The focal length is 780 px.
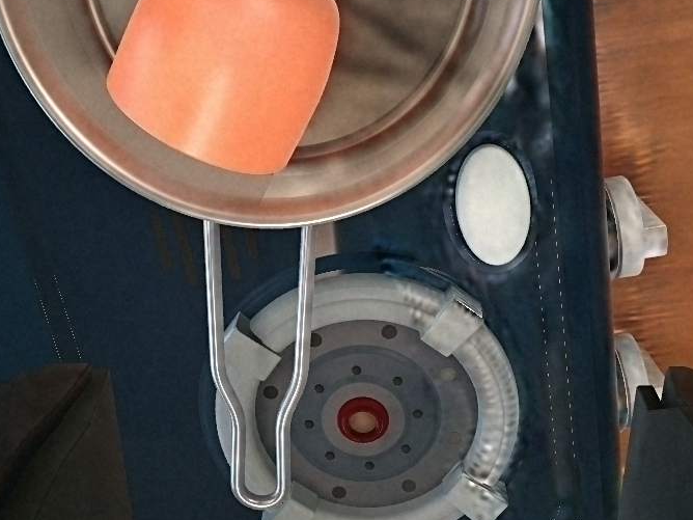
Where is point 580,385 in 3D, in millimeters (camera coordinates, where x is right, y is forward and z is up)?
(61, 204, -33)

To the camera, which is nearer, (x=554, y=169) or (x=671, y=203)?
(x=554, y=169)

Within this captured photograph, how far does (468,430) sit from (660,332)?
0.254ft

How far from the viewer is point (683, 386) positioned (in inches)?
2.84

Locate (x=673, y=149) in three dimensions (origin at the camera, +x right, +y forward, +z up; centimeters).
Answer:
(9.4, 22.5, 3.2)

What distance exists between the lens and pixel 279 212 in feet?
0.491

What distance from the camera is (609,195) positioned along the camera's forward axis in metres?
0.207

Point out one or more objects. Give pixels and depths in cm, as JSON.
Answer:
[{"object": "white stove button", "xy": [496, 212], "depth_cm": 18.7}, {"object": "stove knob", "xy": [637, 230], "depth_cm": 20.2}]

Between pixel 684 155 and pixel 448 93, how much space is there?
10.0cm

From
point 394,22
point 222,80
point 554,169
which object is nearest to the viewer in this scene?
point 222,80

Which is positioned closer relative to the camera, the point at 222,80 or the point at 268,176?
the point at 222,80

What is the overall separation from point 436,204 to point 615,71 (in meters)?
0.071

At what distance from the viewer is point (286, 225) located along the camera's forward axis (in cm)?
15.0

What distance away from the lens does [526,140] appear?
0.608 feet

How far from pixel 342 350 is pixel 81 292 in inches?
2.73

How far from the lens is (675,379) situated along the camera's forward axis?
73 millimetres

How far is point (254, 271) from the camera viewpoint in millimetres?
198

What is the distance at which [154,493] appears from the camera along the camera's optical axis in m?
0.222
